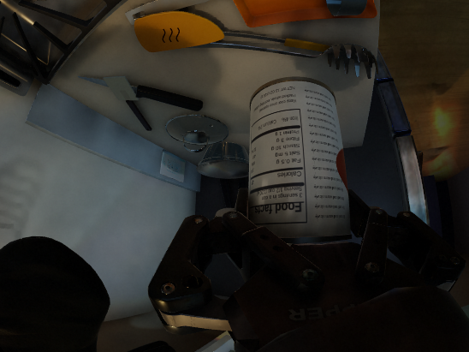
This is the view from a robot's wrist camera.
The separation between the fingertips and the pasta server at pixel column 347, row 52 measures 236 millimeters.
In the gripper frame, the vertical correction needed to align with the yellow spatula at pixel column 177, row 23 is 183 millimeters up.
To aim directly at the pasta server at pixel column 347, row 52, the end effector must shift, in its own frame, up.
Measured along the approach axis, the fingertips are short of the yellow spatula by 120 millimeters.
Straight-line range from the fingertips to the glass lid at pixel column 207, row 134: 416 millimeters.
